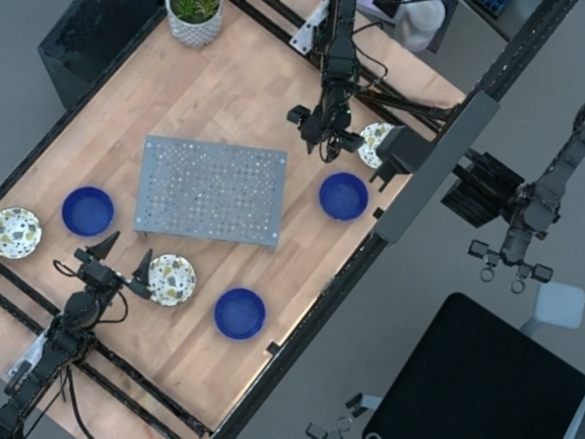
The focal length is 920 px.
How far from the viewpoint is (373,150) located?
2.22 m

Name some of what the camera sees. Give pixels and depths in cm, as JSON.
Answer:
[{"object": "patterned bowl", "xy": [24, 238], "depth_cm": 210.0}, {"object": "blue bowl", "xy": [244, 305], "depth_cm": 212.0}, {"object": "grey perforated shelf riser", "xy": [141, 213], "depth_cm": 200.8}]

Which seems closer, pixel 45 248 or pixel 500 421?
pixel 45 248

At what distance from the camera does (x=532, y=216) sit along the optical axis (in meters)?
1.93

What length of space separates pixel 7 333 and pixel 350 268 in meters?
1.25

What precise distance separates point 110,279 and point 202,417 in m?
0.42

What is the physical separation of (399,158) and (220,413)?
1.13 meters

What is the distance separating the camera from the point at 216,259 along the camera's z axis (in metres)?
2.14

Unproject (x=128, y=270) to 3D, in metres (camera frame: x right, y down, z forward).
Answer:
(-0.378, 0.118, 2.116)

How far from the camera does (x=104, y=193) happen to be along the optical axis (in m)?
2.10

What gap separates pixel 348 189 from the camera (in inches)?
86.57

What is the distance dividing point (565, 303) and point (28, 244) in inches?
51.77

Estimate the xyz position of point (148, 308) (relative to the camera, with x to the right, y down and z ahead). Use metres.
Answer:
(-0.329, 0.204, 2.103)

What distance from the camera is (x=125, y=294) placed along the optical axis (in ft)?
6.91

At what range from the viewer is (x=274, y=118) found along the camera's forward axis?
2222 mm

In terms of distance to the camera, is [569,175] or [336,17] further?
[569,175]

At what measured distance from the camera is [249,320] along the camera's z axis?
2.11 metres

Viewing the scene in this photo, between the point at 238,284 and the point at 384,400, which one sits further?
the point at 384,400
